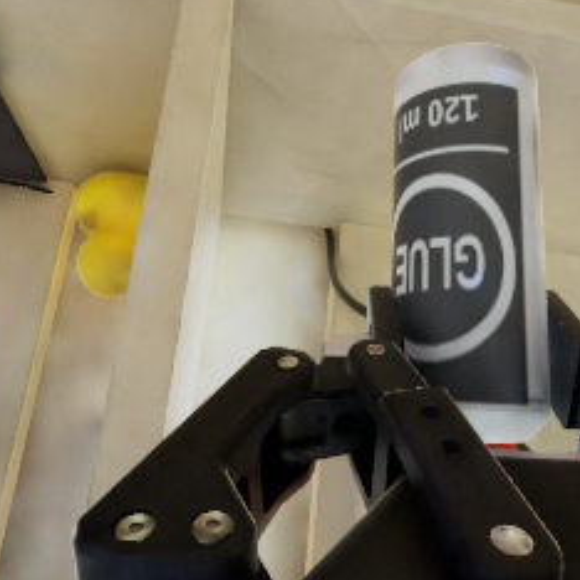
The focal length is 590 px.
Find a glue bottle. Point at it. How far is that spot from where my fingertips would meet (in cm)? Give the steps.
Where the fingertips would meet: pixel (458, 316), depth: about 17.1 cm
Glue bottle: pixel (501, 325), depth: about 14.0 cm
Forward = object depth - fingertip depth = 14.0 - 17.1 = -3.1 cm
Right of the fingertips: about 0.3 cm
Down from the fingertips: about -0.1 cm
Total distance = sqrt(forward^2 + right^2 + down^2) = sqrt((-3.1)^2 + 0.3^2 + (-0.1)^2) = 3.1 cm
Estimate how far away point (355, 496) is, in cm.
38.7
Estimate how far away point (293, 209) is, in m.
0.43
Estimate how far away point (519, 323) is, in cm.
14.1
